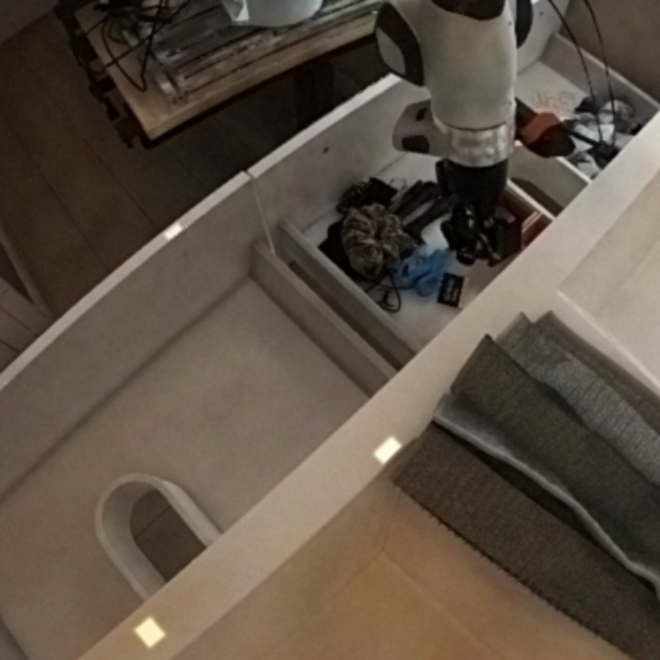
Let me know whether the scrunchie at (x=365, y=226) is farther from the camera than 180 centimetres.
[A] No
[B] Yes
Answer: [A] No
I want to know how far the towel at (x=560, y=412) is from the camera.
[A] 69.1 centimetres
[B] 131.1 centimetres
[C] 36.5 centimetres
[D] 19.2 centimetres
Answer: [C] 36.5 centimetres
Distance of the surface at (x=120, y=552) from the lens?
[A] 13.0 centimetres
[B] 21.6 centimetres
[C] 59.6 centimetres
[D] 35.9 centimetres
Answer: [C] 59.6 centimetres
